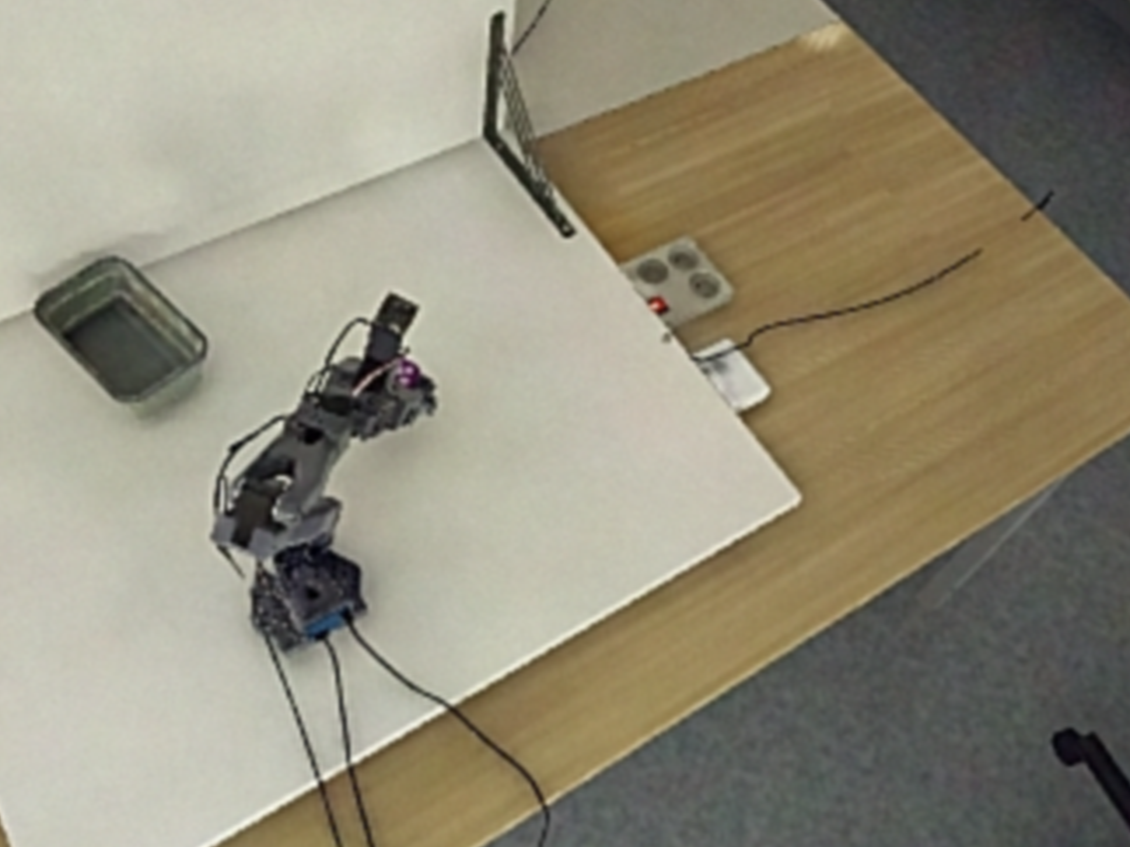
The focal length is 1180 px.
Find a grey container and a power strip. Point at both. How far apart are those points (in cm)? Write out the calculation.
Grey container: pixel (120, 313), depth ≈ 127.5 cm
Power strip: pixel (662, 271), depth ≈ 140.4 cm
Difference across the image ≈ 60.1 cm
Depth difference = 140.4 − 127.5 = 12.9 cm
Total distance = √(difference across the image² + depth difference²) = √(60.1² + 12.9²) = 61.5 cm
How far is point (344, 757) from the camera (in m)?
1.048
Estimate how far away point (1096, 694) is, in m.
1.969
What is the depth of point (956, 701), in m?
1.936
